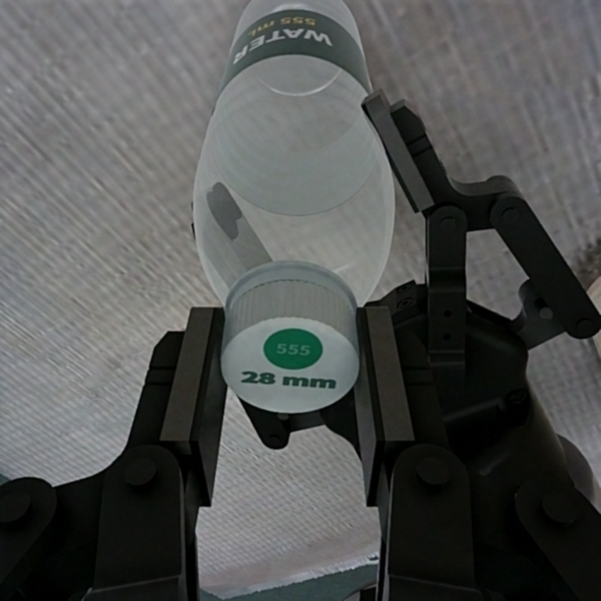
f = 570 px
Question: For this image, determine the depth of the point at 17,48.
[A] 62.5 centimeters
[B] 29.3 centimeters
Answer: B

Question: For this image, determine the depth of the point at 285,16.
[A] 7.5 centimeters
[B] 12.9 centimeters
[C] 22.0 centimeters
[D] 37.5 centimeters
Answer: C

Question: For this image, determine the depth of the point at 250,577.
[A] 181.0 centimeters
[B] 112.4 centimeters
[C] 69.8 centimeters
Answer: C

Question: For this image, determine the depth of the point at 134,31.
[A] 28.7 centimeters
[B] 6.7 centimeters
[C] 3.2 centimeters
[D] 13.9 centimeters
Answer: A

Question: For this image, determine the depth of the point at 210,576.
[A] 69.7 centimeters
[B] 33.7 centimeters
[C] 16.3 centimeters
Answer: A

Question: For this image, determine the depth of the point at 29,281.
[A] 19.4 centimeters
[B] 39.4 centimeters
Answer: B

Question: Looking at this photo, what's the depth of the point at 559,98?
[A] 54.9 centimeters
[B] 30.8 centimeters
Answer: B

